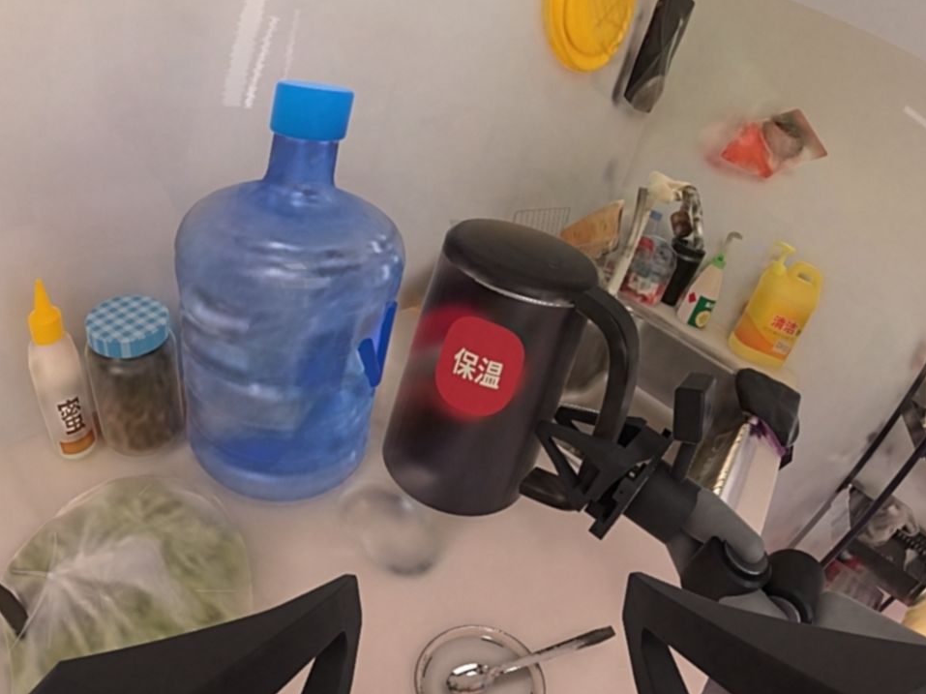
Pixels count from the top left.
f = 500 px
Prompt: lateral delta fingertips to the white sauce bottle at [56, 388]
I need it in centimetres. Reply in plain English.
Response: From here, 35.7 cm left.

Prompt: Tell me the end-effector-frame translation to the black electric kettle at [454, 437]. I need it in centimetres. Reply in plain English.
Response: Go 2.4 cm left, 6.2 cm down and 29.9 cm forward.

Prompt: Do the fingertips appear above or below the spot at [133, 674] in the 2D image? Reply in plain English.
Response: The fingertips appear above the spot at [133, 674] in the 2D image.

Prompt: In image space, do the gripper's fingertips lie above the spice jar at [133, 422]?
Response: No.

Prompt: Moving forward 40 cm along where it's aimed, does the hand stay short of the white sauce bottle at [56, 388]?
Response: No

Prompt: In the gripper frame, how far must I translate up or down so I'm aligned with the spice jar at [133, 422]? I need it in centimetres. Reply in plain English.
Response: The TCP, moving up or down in the tool frame to center on the spice jar at [133, 422], needs to go 4.6 cm down.

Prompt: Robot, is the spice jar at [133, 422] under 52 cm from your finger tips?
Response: Yes

